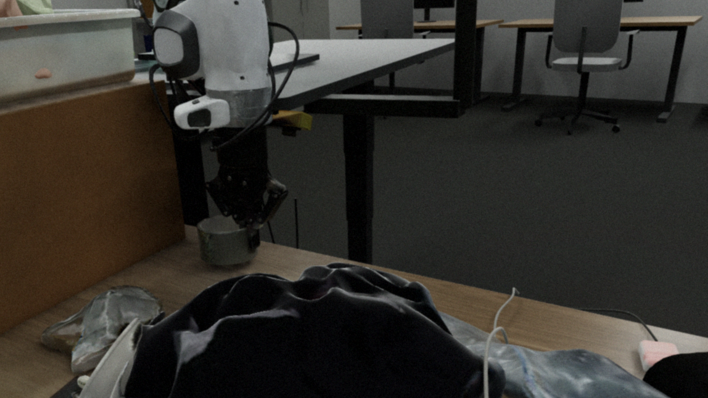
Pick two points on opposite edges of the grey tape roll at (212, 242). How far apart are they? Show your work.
Actual size: about 7.6 cm
Opposite edges: (198, 243), (247, 237)
Size in pixels = sqrt((247 - 198)^2 + (243 - 237)^2) = 49 px
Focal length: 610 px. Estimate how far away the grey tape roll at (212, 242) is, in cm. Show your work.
Distance from the camera = focal length * actual size / size in pixels = 610 * 7.6 / 49 = 94.6 cm
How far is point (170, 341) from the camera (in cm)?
48.2
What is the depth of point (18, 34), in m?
0.73
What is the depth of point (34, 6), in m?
0.78
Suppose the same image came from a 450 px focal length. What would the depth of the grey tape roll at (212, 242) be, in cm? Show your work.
Distance from the camera = focal length * actual size / size in pixels = 450 * 7.6 / 49 = 69.8 cm
